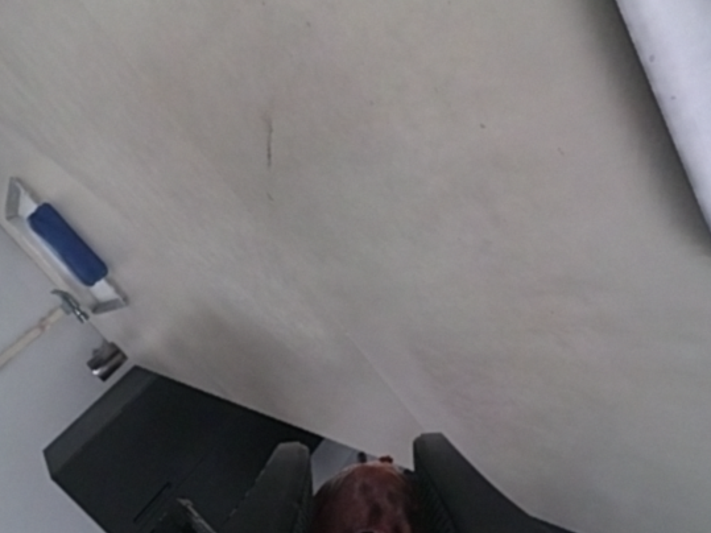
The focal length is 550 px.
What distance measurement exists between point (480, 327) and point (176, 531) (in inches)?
7.98

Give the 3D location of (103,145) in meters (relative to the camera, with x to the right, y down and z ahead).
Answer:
(-0.249, -0.123, 0.520)

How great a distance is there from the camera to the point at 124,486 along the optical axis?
151.7cm

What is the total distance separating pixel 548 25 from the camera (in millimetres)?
164

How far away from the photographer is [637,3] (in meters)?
0.133

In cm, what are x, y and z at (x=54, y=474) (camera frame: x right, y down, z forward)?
(-76.1, 50.5, 144.6)

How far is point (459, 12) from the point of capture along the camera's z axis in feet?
0.588

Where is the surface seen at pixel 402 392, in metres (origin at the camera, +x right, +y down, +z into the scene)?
(0.037, 0.095, 0.454)

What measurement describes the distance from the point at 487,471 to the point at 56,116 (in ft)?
1.761

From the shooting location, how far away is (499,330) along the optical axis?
0.304 m

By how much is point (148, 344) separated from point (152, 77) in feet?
3.246

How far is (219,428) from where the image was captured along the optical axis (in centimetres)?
166.1

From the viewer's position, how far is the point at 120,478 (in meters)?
1.512

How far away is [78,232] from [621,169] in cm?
91.3

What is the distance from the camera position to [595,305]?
242 millimetres

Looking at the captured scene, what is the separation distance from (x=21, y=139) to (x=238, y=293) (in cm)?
43.1

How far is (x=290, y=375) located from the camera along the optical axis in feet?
2.092
